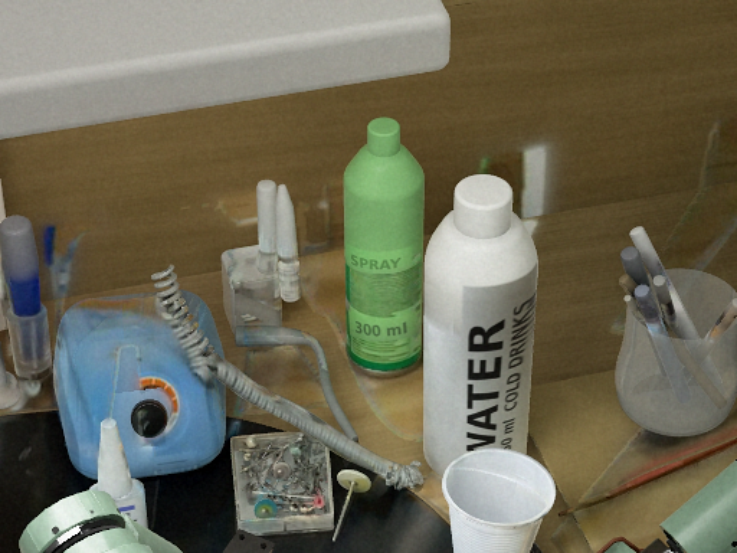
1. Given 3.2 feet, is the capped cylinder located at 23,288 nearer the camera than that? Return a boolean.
False
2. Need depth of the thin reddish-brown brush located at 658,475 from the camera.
5.4 feet
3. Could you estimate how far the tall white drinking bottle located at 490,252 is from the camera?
5.0 feet
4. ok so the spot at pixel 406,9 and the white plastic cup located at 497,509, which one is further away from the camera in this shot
The white plastic cup located at 497,509
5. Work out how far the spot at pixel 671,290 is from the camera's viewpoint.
5.5 feet
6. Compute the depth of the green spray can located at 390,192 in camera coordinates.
5.4 feet
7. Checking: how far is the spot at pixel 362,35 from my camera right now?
3.2 feet
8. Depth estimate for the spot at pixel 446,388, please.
5.3 feet
